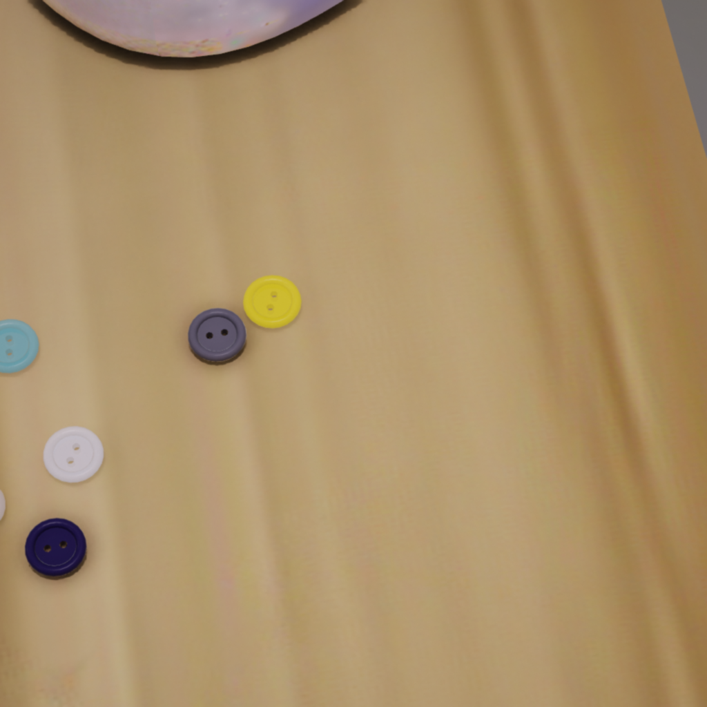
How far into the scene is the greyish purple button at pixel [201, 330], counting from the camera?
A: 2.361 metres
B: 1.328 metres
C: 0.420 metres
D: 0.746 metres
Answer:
C: 0.420 metres
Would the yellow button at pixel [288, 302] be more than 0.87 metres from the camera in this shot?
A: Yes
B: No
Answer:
B: No
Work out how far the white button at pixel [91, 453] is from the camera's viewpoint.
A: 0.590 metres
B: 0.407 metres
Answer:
B: 0.407 metres
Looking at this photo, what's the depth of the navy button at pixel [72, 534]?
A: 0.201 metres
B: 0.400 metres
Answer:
B: 0.400 metres
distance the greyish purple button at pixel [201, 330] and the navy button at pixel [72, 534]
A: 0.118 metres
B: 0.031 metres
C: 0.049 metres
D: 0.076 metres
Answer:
C: 0.049 metres
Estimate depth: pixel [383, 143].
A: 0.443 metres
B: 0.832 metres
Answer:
A: 0.443 metres
